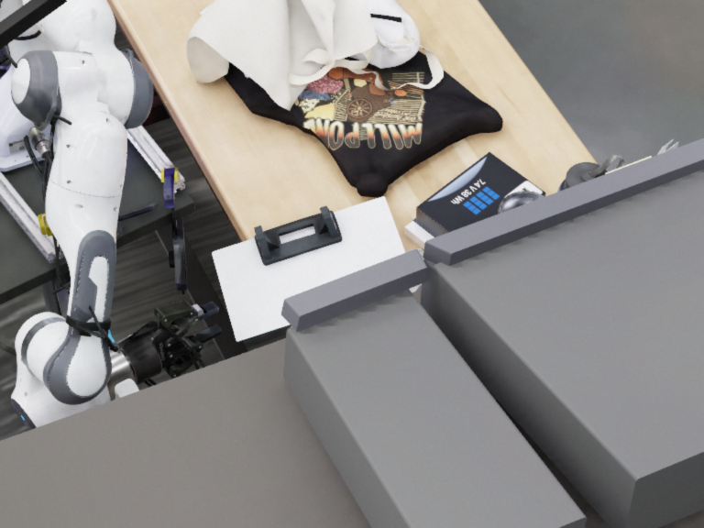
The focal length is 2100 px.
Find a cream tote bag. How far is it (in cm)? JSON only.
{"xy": [290, 59], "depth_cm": 355.7}
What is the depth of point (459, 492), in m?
1.931
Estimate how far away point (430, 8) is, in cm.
379.0
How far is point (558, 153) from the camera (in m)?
3.563
